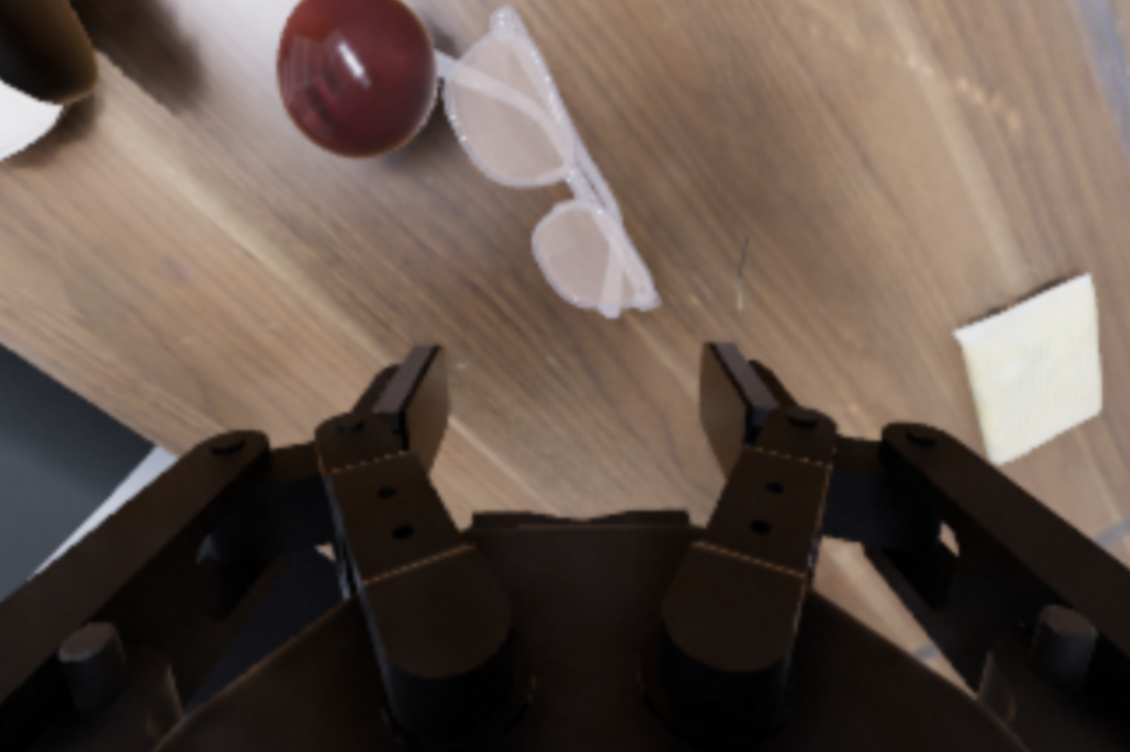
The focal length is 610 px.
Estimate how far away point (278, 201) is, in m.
0.261
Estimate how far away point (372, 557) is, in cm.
7.0
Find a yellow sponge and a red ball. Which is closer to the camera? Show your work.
Yellow sponge: pixel (1061, 382), depth ≈ 35.9 cm
Red ball: pixel (341, 106), depth ≈ 20.5 cm
Compare the depths: 20.5 < 35.9
Answer: red ball
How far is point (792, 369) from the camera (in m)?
0.342
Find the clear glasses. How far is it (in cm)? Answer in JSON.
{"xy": [519, 134], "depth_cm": 24.4}
